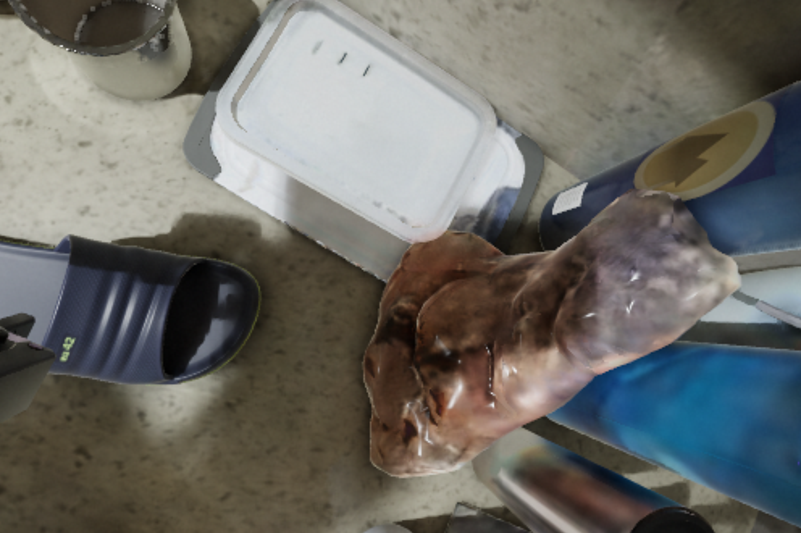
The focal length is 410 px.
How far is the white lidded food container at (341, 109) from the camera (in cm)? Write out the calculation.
Actual size ≈ 22.8 cm
Edge pixels: (248, 48), (468, 187)
Apparent size = sqrt((468 - 248)^2 + (187 - 48)^2) = 260 px
Distance from the camera = focal length * actual size / apparent size = 410 * 22.8 / 260 = 36.0 cm
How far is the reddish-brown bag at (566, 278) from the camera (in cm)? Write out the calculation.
Actual size ≈ 26.5 cm
Edge pixels: (370, 395), (686, 208)
Apparent size = sqrt((686 - 370)^2 + (395 - 208)^2) = 367 px
Distance from the camera = focal length * actual size / apparent size = 410 * 26.5 / 367 = 29.6 cm
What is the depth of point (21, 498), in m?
0.32
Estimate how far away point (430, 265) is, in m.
0.37
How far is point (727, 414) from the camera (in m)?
0.23
